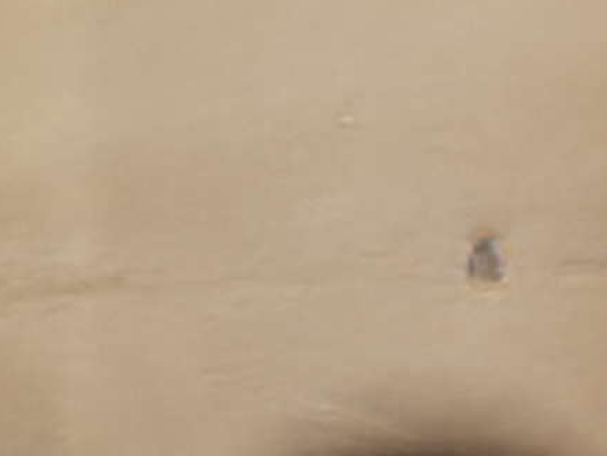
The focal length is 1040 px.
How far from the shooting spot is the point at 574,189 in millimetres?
123

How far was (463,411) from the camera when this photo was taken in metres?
0.13

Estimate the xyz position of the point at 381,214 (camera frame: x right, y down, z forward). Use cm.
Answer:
(0.9, -0.2, 12.7)

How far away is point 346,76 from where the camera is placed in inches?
4.95

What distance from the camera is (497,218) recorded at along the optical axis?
125 mm

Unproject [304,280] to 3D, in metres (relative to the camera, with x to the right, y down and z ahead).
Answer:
(0.000, 0.006, 0.129)

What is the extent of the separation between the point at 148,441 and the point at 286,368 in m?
0.02

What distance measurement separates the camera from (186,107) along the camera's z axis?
0.13 m

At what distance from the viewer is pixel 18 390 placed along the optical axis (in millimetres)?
136

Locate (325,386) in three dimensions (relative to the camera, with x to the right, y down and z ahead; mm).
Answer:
(3, 20, 130)

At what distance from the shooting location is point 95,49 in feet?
0.43

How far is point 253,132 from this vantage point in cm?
12.8

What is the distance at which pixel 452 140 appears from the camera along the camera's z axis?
0.12 m
